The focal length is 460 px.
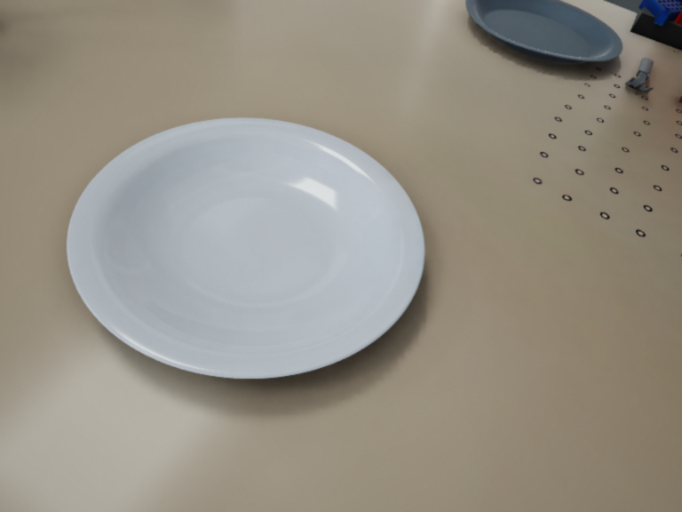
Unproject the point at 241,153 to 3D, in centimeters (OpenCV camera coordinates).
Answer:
(-5.9, -6.1, 27.3)

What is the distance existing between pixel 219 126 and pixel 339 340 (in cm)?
15.5

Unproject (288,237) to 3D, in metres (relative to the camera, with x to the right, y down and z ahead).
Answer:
(-0.029, -0.010, 0.248)

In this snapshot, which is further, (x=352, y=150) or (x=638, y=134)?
(x=638, y=134)

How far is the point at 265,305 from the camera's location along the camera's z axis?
218mm

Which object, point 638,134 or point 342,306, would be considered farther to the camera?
point 638,134

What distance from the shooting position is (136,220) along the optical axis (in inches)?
9.04

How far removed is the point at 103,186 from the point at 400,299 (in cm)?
15.6

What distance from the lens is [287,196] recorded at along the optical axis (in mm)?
268

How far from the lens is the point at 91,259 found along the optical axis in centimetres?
19.9

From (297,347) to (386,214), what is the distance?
0.10 metres

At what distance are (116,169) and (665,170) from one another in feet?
1.28

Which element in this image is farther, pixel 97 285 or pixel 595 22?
pixel 595 22

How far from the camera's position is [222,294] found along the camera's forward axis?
219 millimetres

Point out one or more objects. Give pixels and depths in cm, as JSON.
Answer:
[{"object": "grey plate", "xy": [582, 39], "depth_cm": 50.1}, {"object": "white plate", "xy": [158, 229], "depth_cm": 23.4}]

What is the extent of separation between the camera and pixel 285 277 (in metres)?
0.23

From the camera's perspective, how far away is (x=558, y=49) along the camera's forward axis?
0.47 metres

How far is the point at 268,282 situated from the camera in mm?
228
